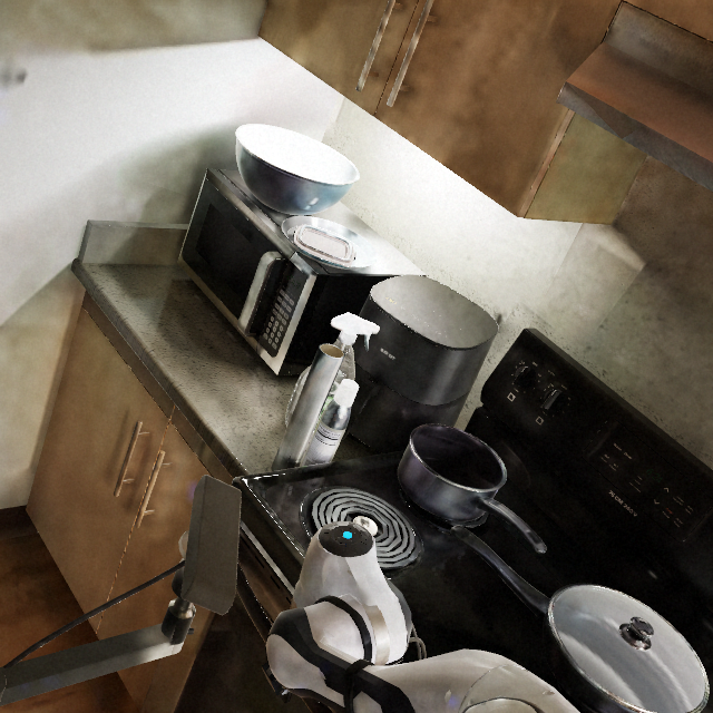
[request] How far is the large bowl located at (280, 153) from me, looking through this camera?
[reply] 2.23 m
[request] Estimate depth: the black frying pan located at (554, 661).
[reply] 1.46 m
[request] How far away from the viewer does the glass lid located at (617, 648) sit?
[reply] 1.46 m
